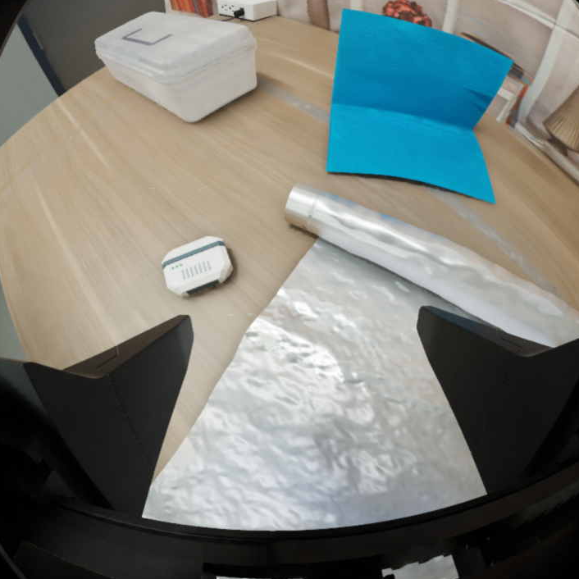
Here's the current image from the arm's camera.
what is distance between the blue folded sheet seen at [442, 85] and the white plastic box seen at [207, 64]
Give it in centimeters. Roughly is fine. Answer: Somewhere around 30 cm.
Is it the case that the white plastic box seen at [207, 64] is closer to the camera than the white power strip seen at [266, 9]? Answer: Yes
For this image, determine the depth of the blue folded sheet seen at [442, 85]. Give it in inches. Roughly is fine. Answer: Maybe 12 in.
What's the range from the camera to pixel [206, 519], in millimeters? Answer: The depth is 192 mm.
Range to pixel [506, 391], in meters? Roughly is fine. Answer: Around 0.06 m.
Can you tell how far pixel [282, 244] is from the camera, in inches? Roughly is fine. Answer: Close to 11 in.
